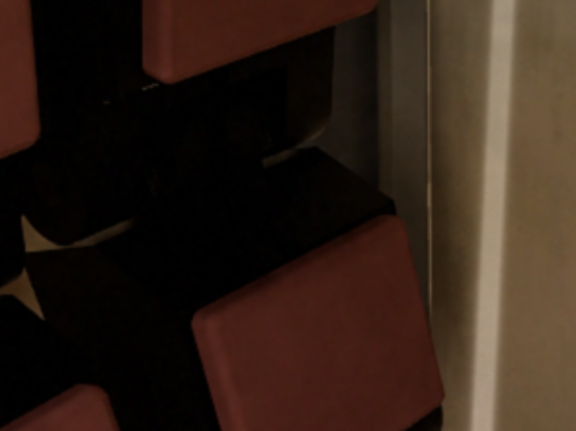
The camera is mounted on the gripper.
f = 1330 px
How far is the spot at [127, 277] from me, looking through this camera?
About 107 mm

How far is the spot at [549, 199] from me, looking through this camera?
About 171 mm

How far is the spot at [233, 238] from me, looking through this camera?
About 112 mm

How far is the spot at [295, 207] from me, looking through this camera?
About 117 mm

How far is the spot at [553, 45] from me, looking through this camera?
About 170 mm

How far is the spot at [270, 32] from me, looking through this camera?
About 102 mm

